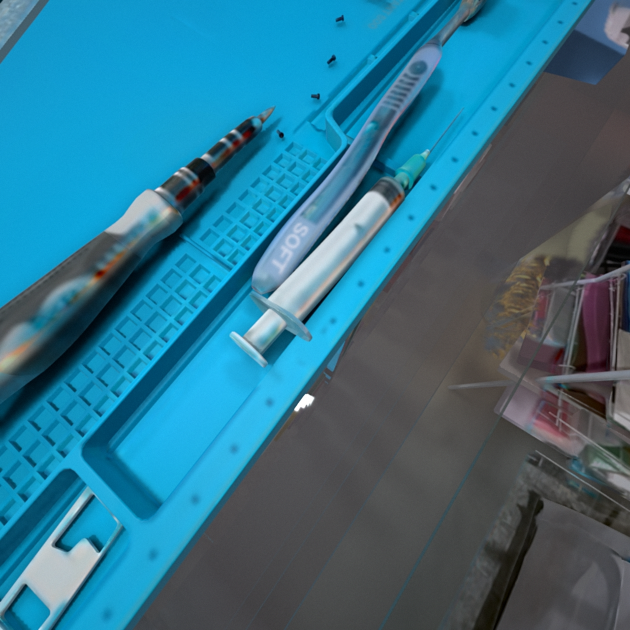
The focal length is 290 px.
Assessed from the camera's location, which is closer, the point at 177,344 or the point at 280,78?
the point at 177,344

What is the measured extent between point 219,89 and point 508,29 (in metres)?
0.144

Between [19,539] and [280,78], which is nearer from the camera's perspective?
[19,539]

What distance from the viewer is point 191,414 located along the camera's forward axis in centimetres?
9.3

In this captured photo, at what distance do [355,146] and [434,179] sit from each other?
3.1cm

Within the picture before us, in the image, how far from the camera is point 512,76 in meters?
0.119

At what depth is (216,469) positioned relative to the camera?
3.11 inches

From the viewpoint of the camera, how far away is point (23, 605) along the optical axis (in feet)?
0.263

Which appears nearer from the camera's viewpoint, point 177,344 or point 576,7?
point 177,344

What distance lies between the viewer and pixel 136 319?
0.332 ft

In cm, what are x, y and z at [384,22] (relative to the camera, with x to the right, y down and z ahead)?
(3.4, -14.5, 14.2)

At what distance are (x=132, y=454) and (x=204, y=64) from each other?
0.170 metres

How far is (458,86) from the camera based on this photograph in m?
0.131

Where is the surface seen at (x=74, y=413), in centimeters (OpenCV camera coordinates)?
(-8.0, 3.3, 9.4)

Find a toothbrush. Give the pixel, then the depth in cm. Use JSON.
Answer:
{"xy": [289, 253], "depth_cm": 9.3}

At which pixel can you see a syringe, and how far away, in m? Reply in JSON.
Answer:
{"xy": [383, 195], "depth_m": 0.097}

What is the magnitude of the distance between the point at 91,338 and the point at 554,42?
0.223 metres

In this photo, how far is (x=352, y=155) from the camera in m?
0.103

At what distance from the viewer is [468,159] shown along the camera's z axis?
0.107 metres
